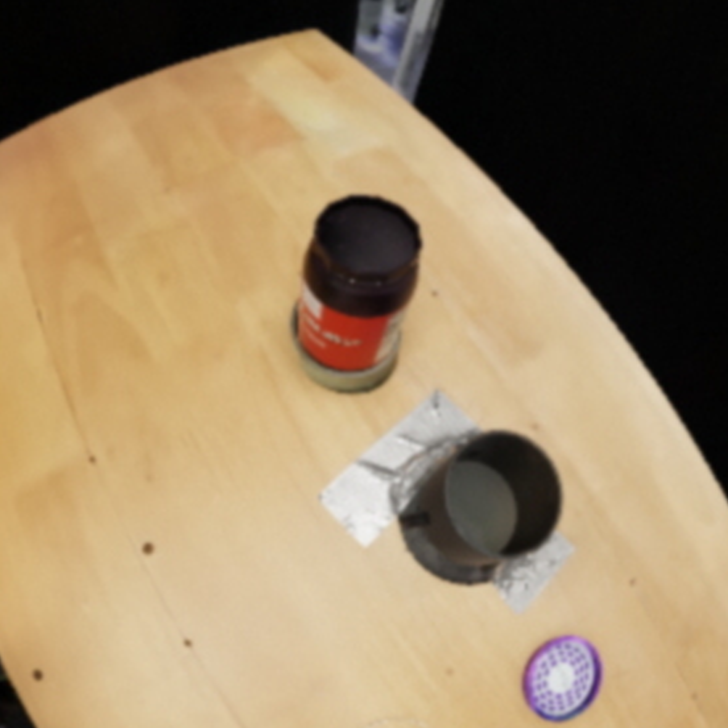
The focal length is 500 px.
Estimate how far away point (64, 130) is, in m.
0.42
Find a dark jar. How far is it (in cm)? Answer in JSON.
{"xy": [378, 267], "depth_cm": 25.9}
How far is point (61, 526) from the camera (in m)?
0.31
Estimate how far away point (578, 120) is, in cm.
56.0
